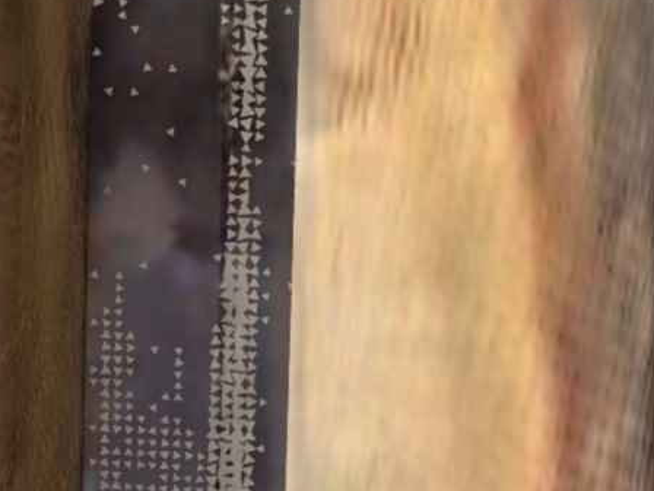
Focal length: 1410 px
Distance of pixel [247, 154] from the lens, in centimetres? Round it. Don't use digits.
twenty-five centimetres
Distance of pixel [162, 203] from the lens, in centimetres? Round it. Don't use digits.
twenty-five centimetres
Distance of pixel [485, 110] from the lens, in centimetres? Round it. Don't use digits.
fourteen centimetres
